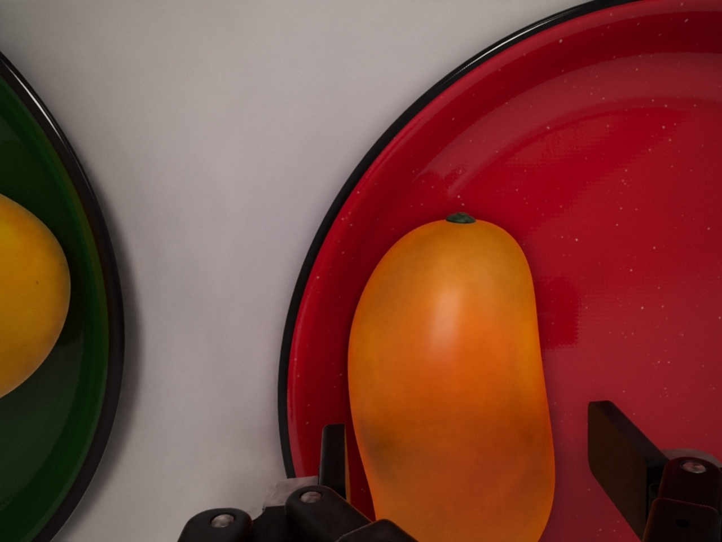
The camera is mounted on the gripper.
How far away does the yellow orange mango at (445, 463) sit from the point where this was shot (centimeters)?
18.7
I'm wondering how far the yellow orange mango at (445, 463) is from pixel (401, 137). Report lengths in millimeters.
93
